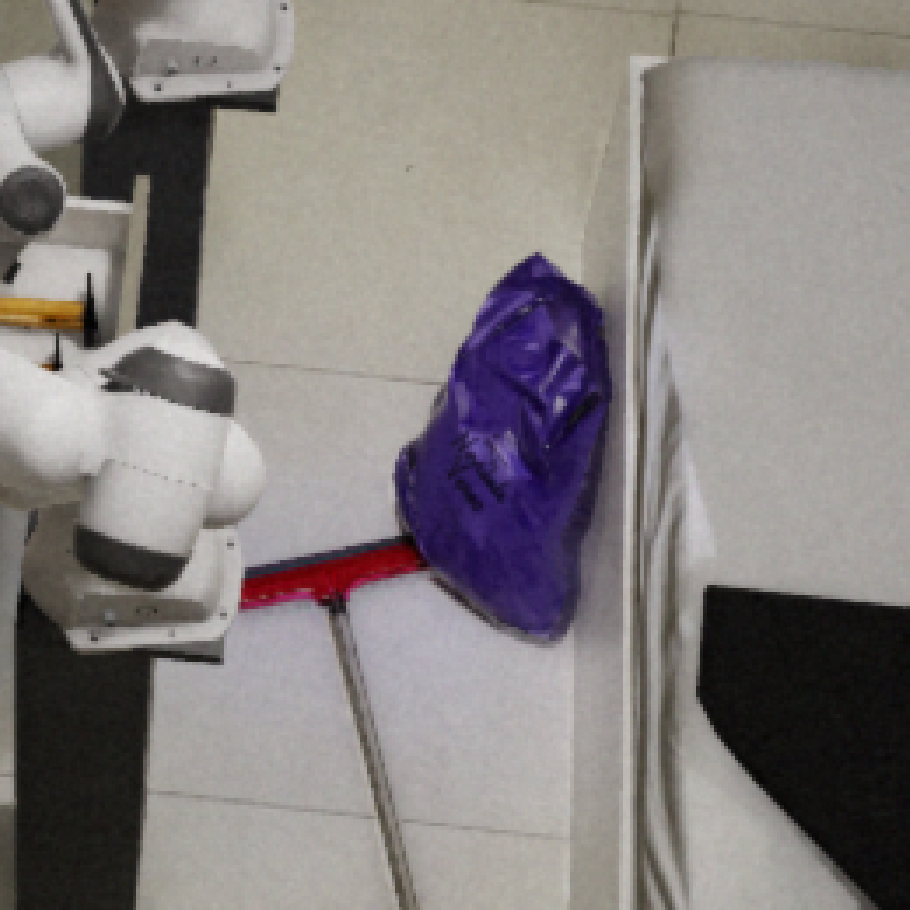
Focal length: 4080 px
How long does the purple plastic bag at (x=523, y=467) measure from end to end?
43 centimeters
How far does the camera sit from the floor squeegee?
499 centimeters
